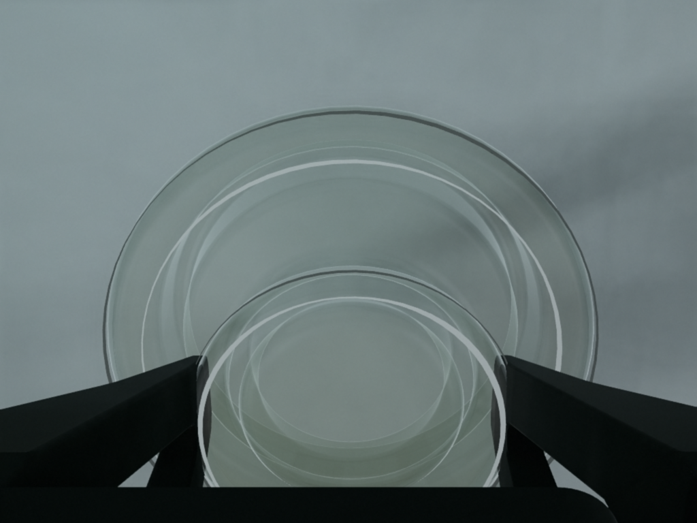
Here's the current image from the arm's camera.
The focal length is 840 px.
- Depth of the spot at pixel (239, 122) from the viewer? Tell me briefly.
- The spot at pixel (239, 122) is at a depth of 18.0cm.
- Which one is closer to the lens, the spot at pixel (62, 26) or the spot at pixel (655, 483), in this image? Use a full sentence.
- In the depth comparison of the spot at pixel (62, 26) and the spot at pixel (655, 483), the closer one is the spot at pixel (655, 483).
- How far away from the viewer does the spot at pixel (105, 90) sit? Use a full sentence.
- Relative to the camera, the spot at pixel (105, 90) sits at a depth of 17.8cm.
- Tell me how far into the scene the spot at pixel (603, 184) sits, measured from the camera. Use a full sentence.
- Looking through the camera, the spot at pixel (603, 184) is about 18.5cm away.
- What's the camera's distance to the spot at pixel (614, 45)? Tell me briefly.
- The spot at pixel (614, 45) sits 17.4cm from the camera.
